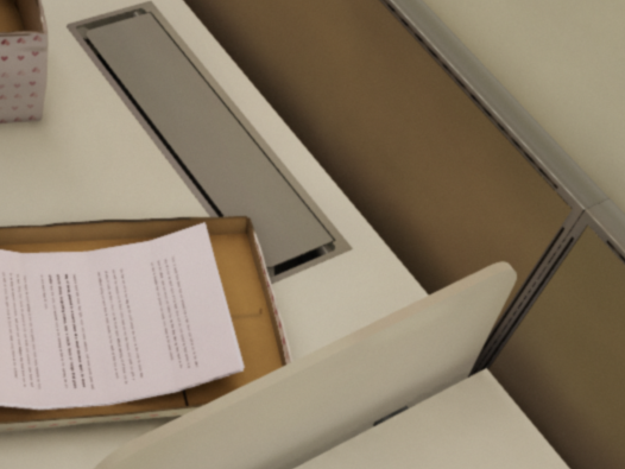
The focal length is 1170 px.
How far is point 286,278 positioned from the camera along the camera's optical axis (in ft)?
4.74

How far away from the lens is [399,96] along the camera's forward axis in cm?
145.3

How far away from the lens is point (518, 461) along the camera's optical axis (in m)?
1.36

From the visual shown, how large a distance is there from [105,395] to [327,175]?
47.1cm

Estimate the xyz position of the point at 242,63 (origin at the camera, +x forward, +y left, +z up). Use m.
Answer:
(1.716, 0.102, 0.246)

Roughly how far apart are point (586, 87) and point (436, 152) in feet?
0.70

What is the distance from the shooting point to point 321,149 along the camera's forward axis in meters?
1.62

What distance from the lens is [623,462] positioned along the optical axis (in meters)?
1.34

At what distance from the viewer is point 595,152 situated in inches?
51.17

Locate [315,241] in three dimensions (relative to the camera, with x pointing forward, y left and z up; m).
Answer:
(1.494, -0.003, -0.010)

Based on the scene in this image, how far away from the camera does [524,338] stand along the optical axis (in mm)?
1408

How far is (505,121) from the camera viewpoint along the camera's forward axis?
132.3 centimetres
